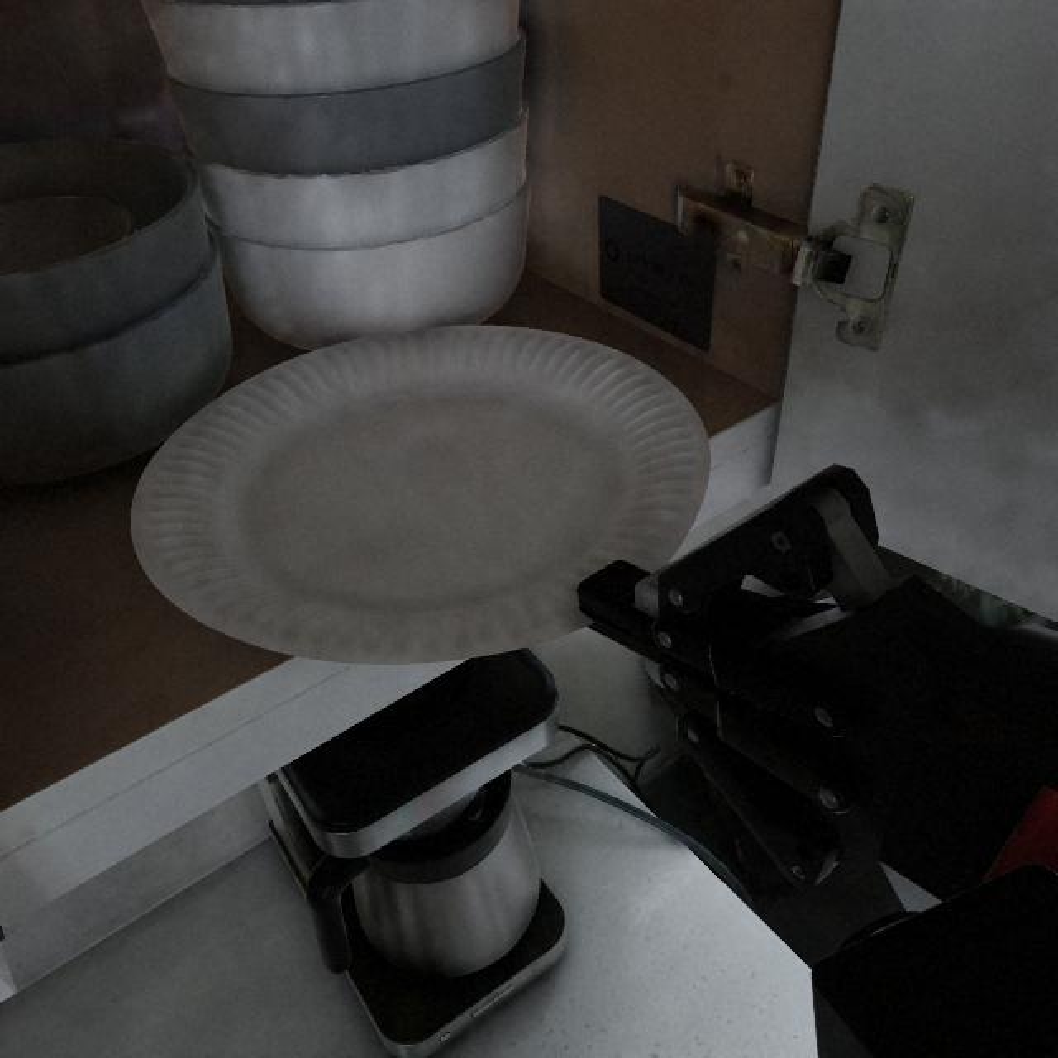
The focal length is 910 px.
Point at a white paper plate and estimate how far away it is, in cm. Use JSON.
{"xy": [407, 468], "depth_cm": 38.3}
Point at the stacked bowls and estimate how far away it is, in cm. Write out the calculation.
Pixel: (407, 275)
Edge pixels: (228, 281), (525, 240)
Size in pixels = sqrt((525 - 228)^2 + (281 - 240)^2) = 300 px
Actual size ≈ 15.2 cm
Distance = focal length * actual size / size in pixels = 910 * 15.2 / 300 = 46.1 cm
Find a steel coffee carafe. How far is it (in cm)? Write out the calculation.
Pixel: (447, 936)
Edge pixels: (319, 951), (533, 851)
Size in pixels = sqrt((533 - 319)^2 + (951 - 851)^2) = 236 px
Actual size ≈ 17.7 cm
Distance = focal length * actual size / size in pixels = 910 * 17.7 / 236 = 68.2 cm
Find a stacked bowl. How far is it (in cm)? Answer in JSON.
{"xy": [462, 177], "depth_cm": 41.7}
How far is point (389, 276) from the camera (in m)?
0.43
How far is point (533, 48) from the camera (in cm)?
46.6
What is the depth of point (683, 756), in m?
1.39
